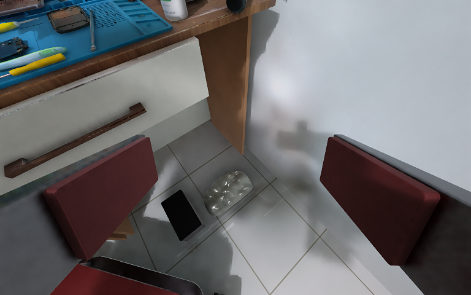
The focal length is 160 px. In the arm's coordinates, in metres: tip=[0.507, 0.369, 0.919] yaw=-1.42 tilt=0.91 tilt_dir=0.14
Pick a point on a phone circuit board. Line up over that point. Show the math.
Phone circuit board: at (3, 53)
Spot straight below the gripper: (237, 237)
Error right in the image: about -0.351 m
Error up in the image: about 0.204 m
Image right, in the arm's axes = (cos(yaw), sin(yaw)) = (cos(-1.42), sin(-1.42)) = (0.150, -0.989)
Image up, in the arm's axes = (-sin(yaw), cos(yaw)) = (0.989, 0.150)
Move = error right * image right + error up * image up = -0.351 * (0.150, -0.989) + 0.204 * (0.989, 0.150) = (0.149, 0.378) m
New position = tip + move = (0.507, 0.369) + (0.149, 0.378) = (0.656, 0.747) m
Distance to move = sqrt(0.149^2 + 0.378^2) = 0.406 m
Lined up to begin with (within 0.02 m)? 0.406 >= 0.02, so no
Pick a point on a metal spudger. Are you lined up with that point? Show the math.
Metal spudger: at (92, 48)
Spot straight below the gripper: (237, 237)
Error right in the image: about -0.227 m
Error up in the image: about 0.221 m
Image right, in the arm's axes = (cos(yaw), sin(yaw)) = (cos(-1.42), sin(-1.42)) = (0.150, -0.989)
Image up, in the arm's axes = (-sin(yaw), cos(yaw)) = (0.989, 0.150)
Move = error right * image right + error up * image up = -0.227 * (0.150, -0.989) + 0.221 * (0.989, 0.150) = (0.185, 0.258) m
New position = tip + move = (0.507, 0.369) + (0.185, 0.258) = (0.692, 0.627) m
Distance to move = sqrt(0.185^2 + 0.258^2) = 0.317 m
Lined up (within 0.02 m)? 0.317 >= 0.02, so no
